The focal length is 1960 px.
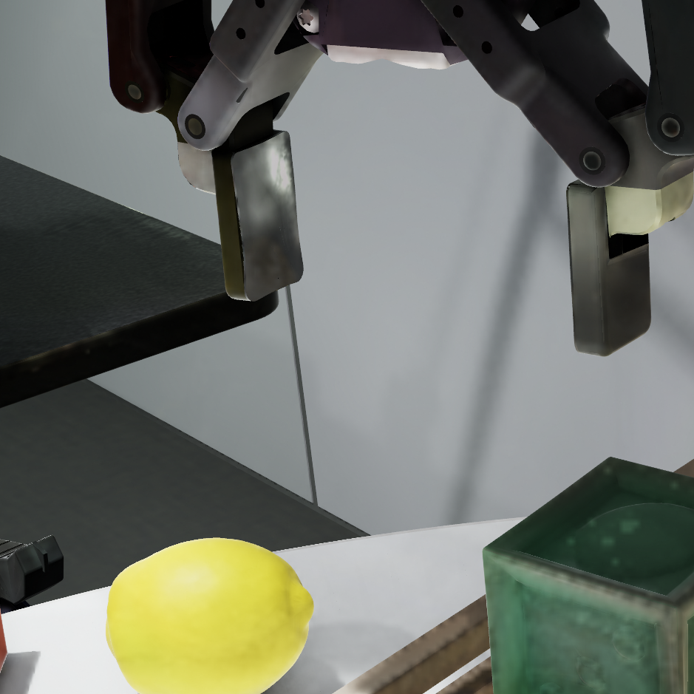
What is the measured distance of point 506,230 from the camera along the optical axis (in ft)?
6.074

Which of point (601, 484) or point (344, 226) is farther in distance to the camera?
point (344, 226)

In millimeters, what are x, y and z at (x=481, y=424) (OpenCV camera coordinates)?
(136, 79, 1987)

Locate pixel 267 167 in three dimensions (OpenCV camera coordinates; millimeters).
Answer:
(-18, -41, 450)

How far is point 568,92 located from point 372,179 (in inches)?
64.41

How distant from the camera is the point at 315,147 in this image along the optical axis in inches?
82.10

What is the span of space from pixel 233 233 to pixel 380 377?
167.5 centimetres

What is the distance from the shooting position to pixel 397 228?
2003 millimetres

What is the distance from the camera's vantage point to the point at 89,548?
231.2 cm

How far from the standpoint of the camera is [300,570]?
0.679 metres

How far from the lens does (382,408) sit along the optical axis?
2.136 metres

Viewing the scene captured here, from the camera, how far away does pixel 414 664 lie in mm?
514

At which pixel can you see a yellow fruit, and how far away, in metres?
[186, 634], 0.572 metres

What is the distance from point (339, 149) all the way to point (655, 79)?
1686 millimetres

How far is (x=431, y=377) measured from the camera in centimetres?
203.7

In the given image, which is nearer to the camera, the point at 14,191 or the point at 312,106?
the point at 14,191

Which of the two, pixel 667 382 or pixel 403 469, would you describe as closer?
pixel 667 382
